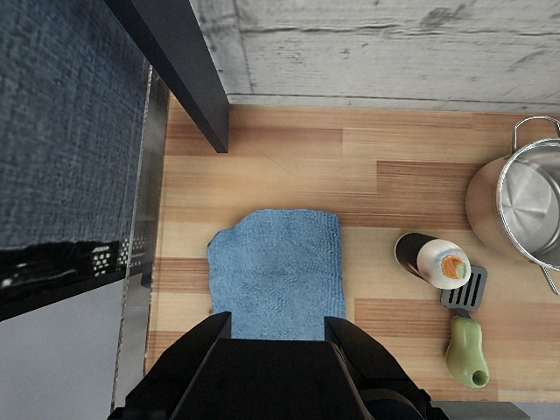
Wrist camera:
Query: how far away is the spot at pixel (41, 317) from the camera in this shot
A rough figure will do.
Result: 25 inches
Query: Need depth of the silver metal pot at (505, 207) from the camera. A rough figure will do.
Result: 6 inches
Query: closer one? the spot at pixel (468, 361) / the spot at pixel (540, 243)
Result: the spot at pixel (468, 361)
